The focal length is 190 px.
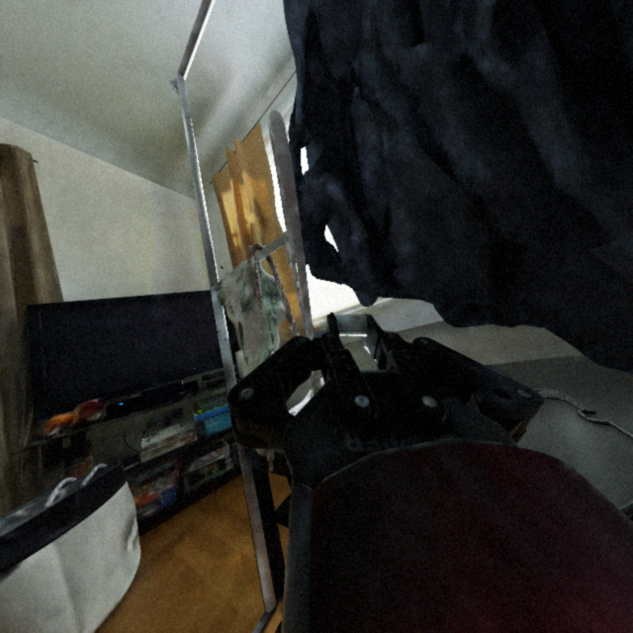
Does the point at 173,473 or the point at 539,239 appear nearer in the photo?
the point at 539,239

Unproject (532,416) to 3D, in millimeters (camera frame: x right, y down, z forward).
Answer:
(90, 42, 80)

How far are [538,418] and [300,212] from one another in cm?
51.7

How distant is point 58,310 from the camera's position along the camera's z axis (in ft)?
3.501

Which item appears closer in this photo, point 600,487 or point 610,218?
point 610,218

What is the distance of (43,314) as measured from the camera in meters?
1.035

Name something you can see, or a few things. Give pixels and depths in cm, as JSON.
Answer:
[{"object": "rod", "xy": [279, 125], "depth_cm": 9.0}, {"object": "clothes rack", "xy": [226, 358], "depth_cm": 50.8}, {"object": "clothes hanger", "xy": [551, 394], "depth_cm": 38.2}]

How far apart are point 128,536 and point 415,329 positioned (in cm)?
148.4

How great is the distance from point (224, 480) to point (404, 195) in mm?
1552

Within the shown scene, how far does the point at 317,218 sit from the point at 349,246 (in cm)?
8.1

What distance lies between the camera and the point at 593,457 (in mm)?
234

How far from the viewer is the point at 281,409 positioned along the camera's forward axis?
0.079 metres

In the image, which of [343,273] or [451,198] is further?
[343,273]

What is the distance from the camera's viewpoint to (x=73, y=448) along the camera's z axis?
106.6 cm

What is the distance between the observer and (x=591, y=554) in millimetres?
25

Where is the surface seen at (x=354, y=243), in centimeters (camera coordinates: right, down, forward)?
(3.9, -7.4, 19.8)

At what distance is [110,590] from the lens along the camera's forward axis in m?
0.615

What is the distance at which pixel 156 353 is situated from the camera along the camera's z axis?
1.239 m
